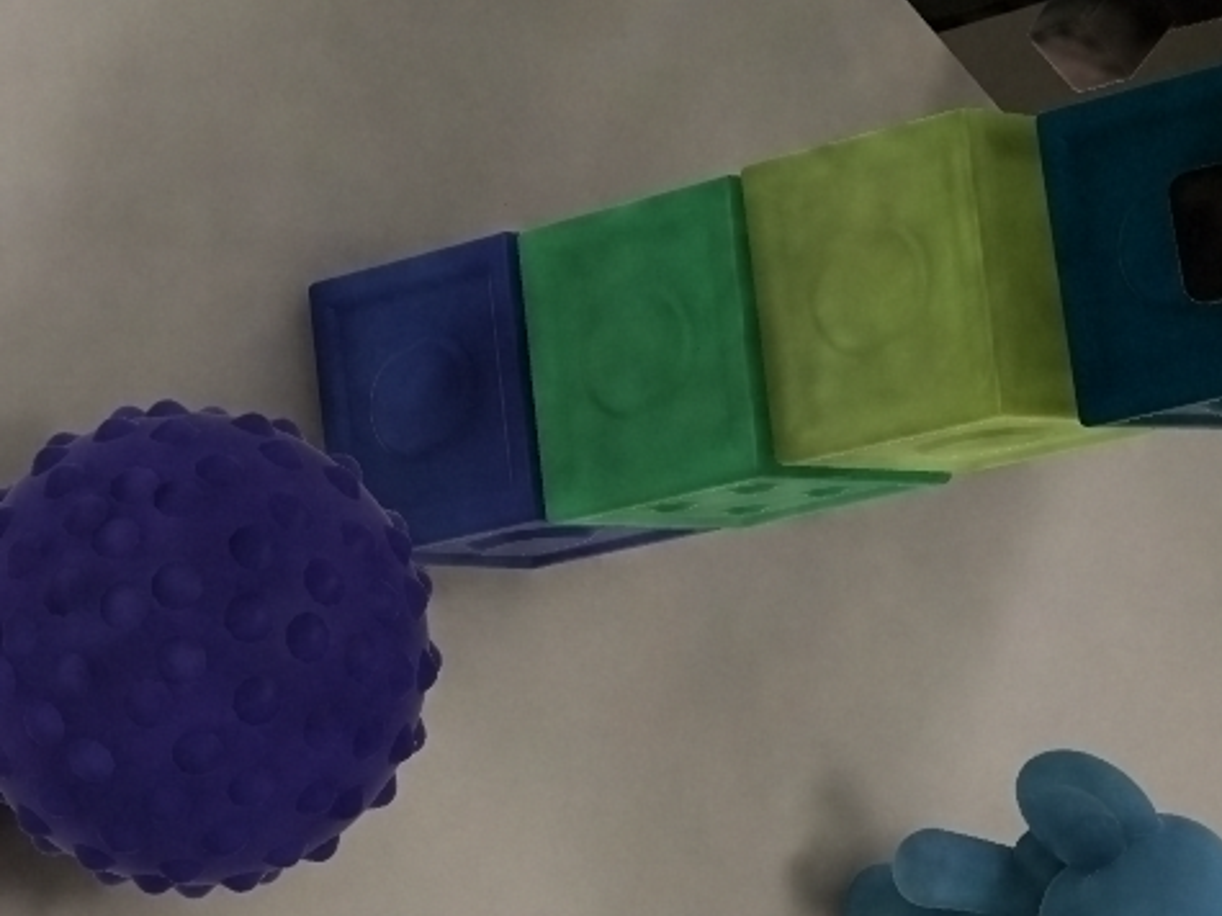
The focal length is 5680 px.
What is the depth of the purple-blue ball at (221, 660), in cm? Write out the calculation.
Actual span ≈ 8.1 cm
Edge pixels: (221, 407), (221, 885)
Apparent span = 885 - 407 = 478 px
Distance from the camera = focal length * actual span / apparent span = 5680 * 8.1 / 478 = 96.3 cm
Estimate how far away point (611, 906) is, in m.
1.108
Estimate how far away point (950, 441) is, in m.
0.998
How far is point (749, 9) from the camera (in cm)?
118.9
